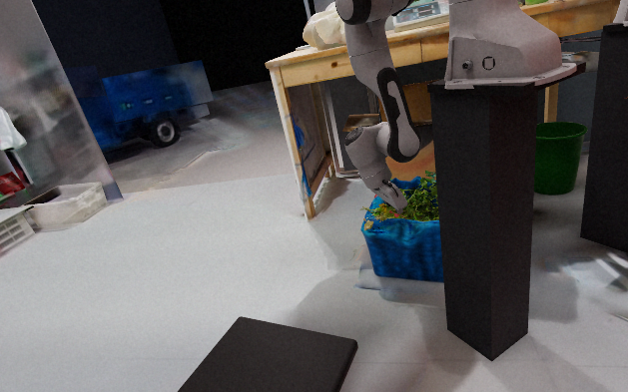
1. What's the depth to the point at (492,247)?
77.8 cm
2. Depth reading at the wooden desk at pixel (307,73)?
148.7 cm
3. Judge whether the blue plastic basket at pixel (394,258) lies more than 50 cm away from the camera.
Yes
4. the point at (614,173) or the point at (510,292) nearer to camera
The point at (510,292)
